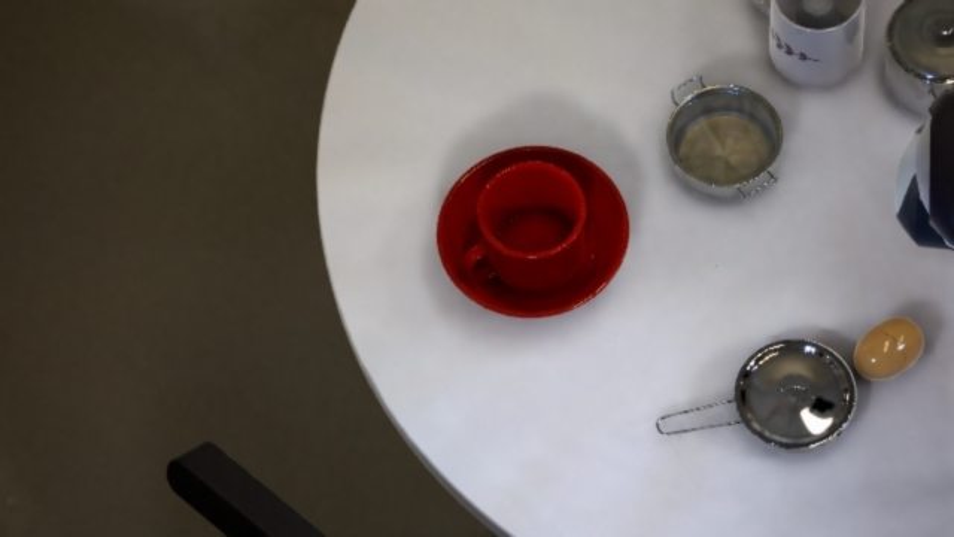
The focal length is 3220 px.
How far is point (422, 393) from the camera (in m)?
2.731
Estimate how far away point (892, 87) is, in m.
2.807
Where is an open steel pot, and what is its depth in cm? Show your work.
Pixel: (723, 158)
Edges: (666, 132), (782, 146)
Span in the image = sqrt((782 - 666)**2 + (146 - 132)**2) = 117 px
True span ~ 10.0 cm
Depth = focal length * true span / span in the image = 3220 * 10.0 / 117 = 275.2 cm
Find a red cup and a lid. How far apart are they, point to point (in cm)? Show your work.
Red cup: pixel (519, 239), depth ~ 278.1 cm
Lid: pixel (777, 400), depth ~ 267.4 cm
Offset across the image ~ 25.1 cm
Depth offset = 278.1 - 267.4 = 10.7 cm
Straight-line distance = sqrt(offset across the image**2 + depth offset**2) = sqrt(25.1**2 + 10.7**2) = 27.3 cm
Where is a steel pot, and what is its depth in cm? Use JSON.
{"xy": [914, 99], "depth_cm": 278.7}
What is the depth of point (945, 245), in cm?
243.9
